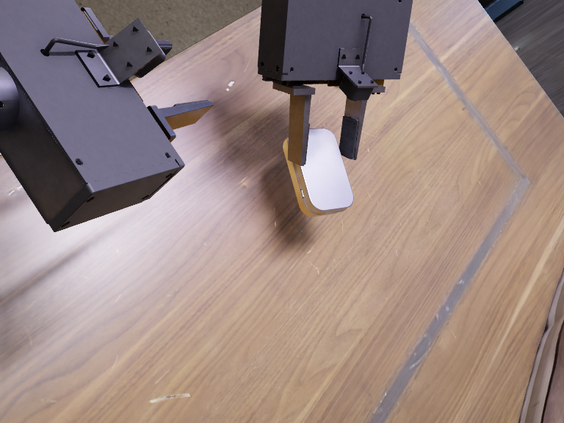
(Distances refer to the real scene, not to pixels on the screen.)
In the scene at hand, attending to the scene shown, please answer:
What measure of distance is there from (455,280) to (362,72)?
0.361m

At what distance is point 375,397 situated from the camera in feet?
2.160

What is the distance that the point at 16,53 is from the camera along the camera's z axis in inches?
12.39

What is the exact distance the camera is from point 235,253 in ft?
2.045

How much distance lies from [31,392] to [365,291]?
385mm

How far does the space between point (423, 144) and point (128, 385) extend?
0.537 metres

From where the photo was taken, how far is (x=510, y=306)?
82.6 centimetres

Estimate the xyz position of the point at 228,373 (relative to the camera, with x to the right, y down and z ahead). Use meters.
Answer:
(-0.055, 0.164, 0.577)

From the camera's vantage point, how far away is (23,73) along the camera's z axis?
0.311m

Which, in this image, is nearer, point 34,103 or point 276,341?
point 34,103

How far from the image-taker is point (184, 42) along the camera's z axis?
1.756 meters

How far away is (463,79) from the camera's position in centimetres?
94.0

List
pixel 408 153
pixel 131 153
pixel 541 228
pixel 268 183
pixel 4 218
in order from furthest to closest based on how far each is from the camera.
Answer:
pixel 541 228 → pixel 408 153 → pixel 268 183 → pixel 4 218 → pixel 131 153

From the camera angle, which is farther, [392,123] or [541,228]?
[541,228]

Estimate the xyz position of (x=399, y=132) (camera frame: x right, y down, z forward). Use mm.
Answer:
(168, -114, 820)

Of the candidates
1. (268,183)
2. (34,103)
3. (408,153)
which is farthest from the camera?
(408,153)

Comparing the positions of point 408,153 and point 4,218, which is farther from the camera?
point 408,153

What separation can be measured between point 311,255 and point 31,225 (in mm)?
308

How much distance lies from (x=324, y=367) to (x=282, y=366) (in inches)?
2.13

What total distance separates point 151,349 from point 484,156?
0.613 metres

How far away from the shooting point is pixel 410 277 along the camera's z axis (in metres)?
0.743

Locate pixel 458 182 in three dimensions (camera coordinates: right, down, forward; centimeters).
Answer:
(26.4, -4.3, 85.3)

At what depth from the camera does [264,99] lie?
712mm
